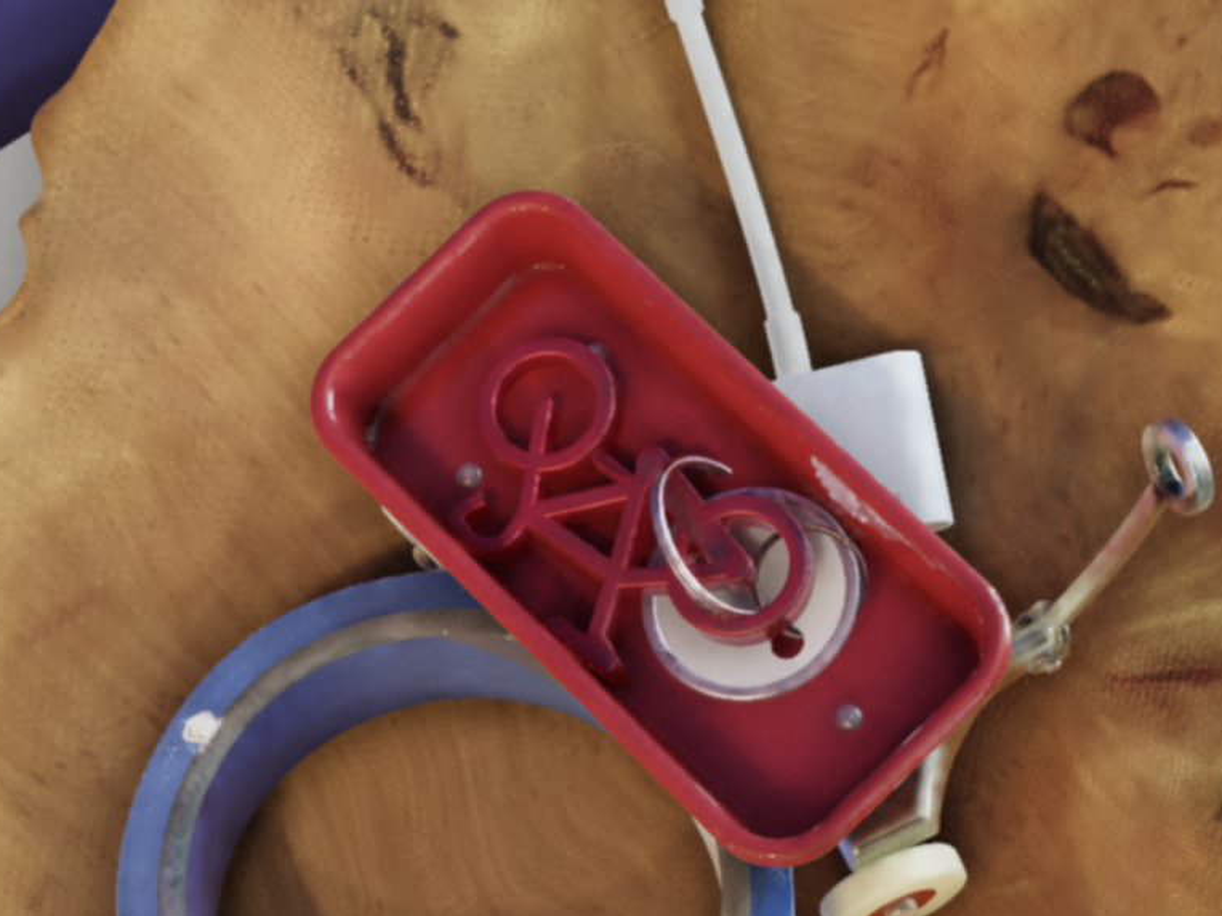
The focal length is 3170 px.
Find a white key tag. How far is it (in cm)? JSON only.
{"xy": [777, 674], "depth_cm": 43.7}
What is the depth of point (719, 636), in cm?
43.5
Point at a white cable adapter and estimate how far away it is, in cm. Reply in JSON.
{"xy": [897, 444], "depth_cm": 46.2}
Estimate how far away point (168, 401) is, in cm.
47.2
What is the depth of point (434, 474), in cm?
45.6
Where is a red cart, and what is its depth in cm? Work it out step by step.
Pixel: (404, 426)
Endpoints: (397, 286), (1010, 682)
Span in pixels = sqrt((1010 - 397)^2 + (682 - 286)^2) = 730 px
Actual span ≈ 10.3 cm
Distance = focal length * actual span / span in pixels = 3170 * 10.3 / 730 = 44.7 cm
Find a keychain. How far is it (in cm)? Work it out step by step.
Pixel: (753, 625)
Endpoints: (477, 416), (755, 644)
Span in pixels = sqrt((755 - 477)^2 + (644 - 416)^2) = 360 px
Actual span ≈ 5.3 cm
Distance = focal length * actual span / span in pixels = 3170 * 5.3 / 360 = 46.7 cm
